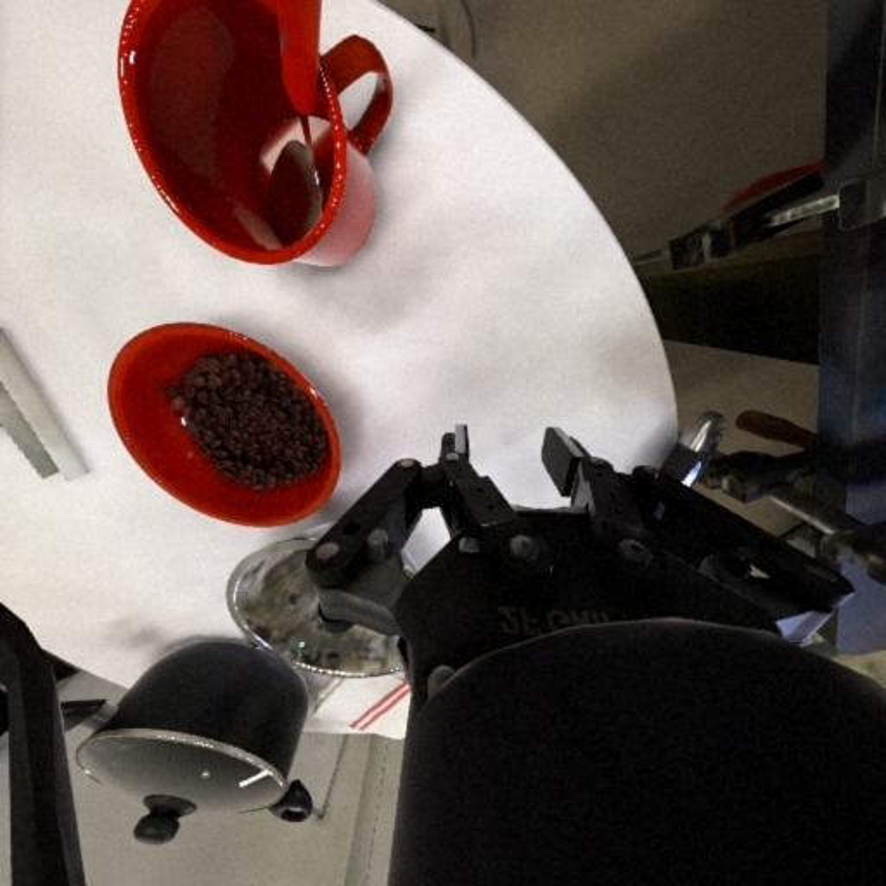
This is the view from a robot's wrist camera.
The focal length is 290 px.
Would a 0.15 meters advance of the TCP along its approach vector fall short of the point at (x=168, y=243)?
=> no
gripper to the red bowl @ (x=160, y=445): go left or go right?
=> left
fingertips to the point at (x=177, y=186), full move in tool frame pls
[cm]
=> left: 15.8 centimeters, up: 11.9 centimeters, forward: 1.7 centimeters
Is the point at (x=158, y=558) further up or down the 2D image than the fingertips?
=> down
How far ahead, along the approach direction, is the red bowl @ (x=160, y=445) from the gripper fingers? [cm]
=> roughly 5.0 centimeters
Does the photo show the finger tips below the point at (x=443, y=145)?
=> yes
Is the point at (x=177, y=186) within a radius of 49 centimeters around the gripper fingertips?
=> yes
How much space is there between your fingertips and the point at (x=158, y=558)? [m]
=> roughly 0.444 meters
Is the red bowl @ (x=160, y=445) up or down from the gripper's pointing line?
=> down
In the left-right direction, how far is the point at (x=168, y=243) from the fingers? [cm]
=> left: 23.3 centimeters
